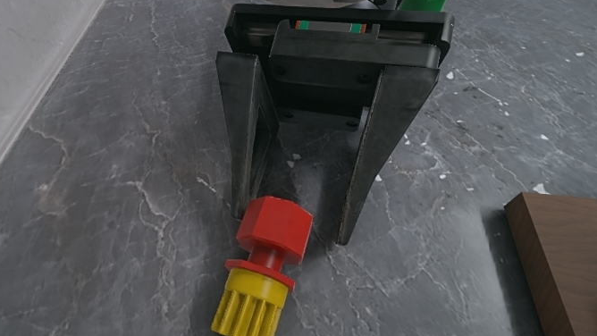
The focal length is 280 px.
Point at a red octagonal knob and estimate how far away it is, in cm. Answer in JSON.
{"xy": [252, 289], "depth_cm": 11.6}
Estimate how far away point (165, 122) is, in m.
0.219
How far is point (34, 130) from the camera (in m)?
0.226
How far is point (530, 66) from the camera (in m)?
0.222
